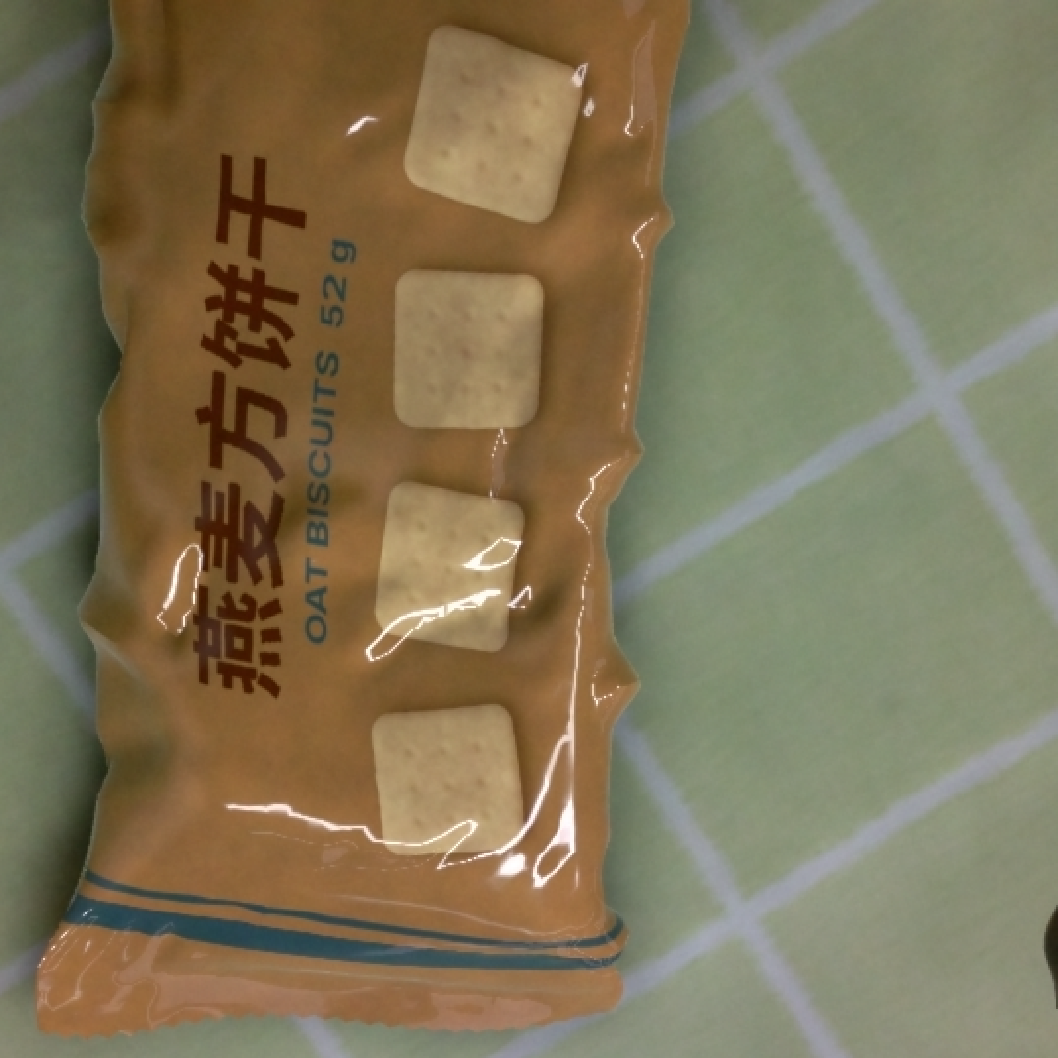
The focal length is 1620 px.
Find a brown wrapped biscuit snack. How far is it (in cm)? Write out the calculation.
Location: (425, 435)
Opposite edges: (100, 503), (605, 532)
Apparent size = sqrt((605 - 100)^2 + (532 - 503)^2) = 506 px
Actual size: about 5.0 cm
Depth = focal length * actual size / apparent size = 1620 * 5.0 / 506 = 16.0 cm
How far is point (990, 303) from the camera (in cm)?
17.2
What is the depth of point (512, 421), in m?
0.160
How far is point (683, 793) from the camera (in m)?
0.181
